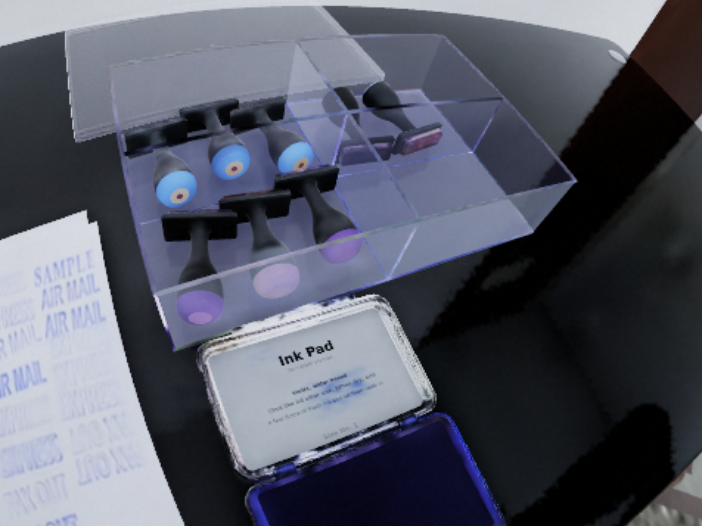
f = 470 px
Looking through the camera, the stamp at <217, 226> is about 23.3 cm away.
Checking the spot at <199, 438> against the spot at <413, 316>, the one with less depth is the spot at <199, 438>.
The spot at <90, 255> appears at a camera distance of 21.7 cm.
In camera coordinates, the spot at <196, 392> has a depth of 19.8 cm.
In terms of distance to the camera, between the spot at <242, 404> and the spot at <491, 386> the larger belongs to the spot at <491, 386>.
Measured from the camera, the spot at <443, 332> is 24.3 cm away.
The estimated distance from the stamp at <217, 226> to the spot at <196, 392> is 8.4 cm.
